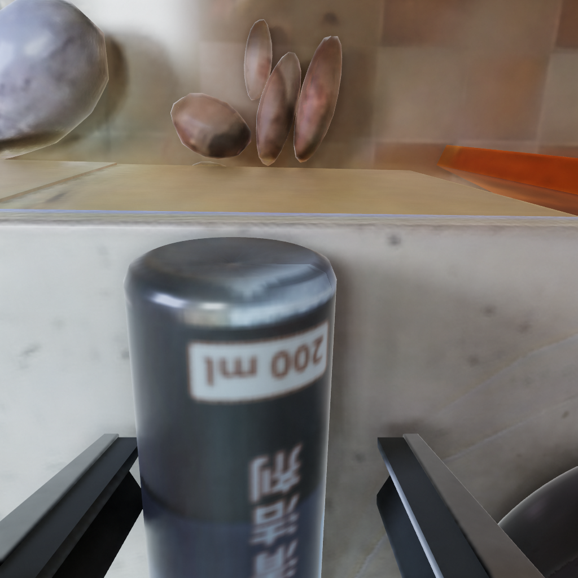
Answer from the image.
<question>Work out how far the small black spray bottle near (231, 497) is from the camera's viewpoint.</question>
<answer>111 mm.</answer>
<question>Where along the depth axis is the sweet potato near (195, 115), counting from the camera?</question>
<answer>765 mm.</answer>
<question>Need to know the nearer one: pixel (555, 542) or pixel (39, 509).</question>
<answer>Pixel (39, 509).</answer>
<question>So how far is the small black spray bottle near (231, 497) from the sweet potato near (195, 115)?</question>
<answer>735 mm.</answer>
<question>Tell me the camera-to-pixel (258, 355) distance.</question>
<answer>102 mm.</answer>
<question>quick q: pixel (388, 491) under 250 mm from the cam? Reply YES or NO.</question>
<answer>YES.</answer>
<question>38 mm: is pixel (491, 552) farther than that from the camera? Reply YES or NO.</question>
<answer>YES.</answer>
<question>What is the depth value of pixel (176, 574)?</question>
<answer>122 mm.</answer>
